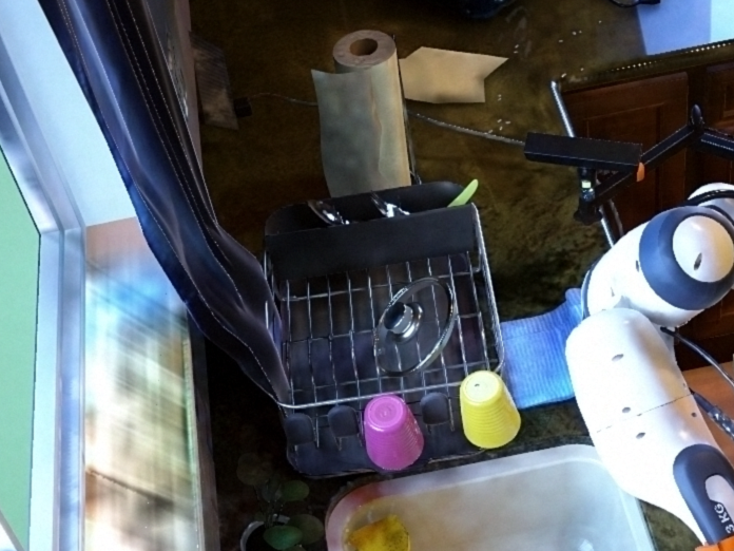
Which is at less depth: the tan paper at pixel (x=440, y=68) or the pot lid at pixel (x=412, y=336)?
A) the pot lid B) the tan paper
A) the pot lid
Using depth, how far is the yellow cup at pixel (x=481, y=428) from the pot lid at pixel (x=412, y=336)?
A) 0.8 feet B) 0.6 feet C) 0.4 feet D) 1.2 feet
B) 0.6 feet
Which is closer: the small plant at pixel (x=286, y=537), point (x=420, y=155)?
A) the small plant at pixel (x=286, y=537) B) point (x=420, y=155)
A) the small plant at pixel (x=286, y=537)
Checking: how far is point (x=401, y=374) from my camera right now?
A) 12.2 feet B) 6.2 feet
B) 6.2 feet
